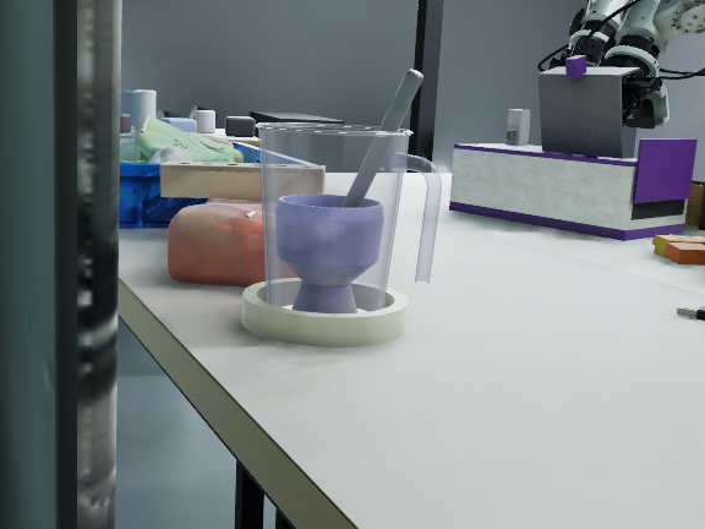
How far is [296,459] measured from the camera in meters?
0.316

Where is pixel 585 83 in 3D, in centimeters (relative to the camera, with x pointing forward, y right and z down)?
(90.3, 24.4, -19.0)

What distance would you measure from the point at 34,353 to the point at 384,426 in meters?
0.171

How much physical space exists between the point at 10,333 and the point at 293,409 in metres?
0.192

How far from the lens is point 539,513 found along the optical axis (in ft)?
0.942

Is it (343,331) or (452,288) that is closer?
(343,331)

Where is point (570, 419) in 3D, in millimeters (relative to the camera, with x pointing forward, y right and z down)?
(375, 95, 68)

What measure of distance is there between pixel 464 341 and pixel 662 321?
0.506 ft

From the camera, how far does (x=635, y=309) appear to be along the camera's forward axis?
587 mm

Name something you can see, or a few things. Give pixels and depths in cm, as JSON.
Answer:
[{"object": "orange block", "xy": [698, 257], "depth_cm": 76.0}, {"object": "container", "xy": [317, 262], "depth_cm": 46.0}, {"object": "light grey block", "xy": [517, 132], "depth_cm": 104.2}]

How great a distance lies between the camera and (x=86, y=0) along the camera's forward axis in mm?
292

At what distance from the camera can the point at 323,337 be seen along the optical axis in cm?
45.6

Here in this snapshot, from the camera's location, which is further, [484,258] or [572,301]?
[484,258]

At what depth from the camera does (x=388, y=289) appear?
527 mm

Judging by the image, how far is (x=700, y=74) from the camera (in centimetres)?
131.4

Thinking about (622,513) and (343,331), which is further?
(343,331)

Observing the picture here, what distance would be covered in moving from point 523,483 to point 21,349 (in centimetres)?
26.5

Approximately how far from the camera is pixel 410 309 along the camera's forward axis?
0.550m
